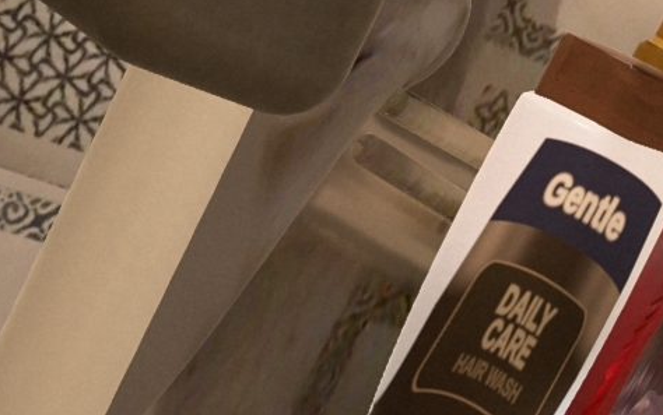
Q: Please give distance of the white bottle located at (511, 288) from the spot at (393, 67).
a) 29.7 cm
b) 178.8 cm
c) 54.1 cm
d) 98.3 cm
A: a)
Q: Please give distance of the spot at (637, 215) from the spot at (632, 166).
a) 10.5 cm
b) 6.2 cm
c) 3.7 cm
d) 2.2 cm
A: d)
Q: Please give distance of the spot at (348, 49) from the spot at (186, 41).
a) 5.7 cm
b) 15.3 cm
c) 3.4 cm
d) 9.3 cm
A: a)
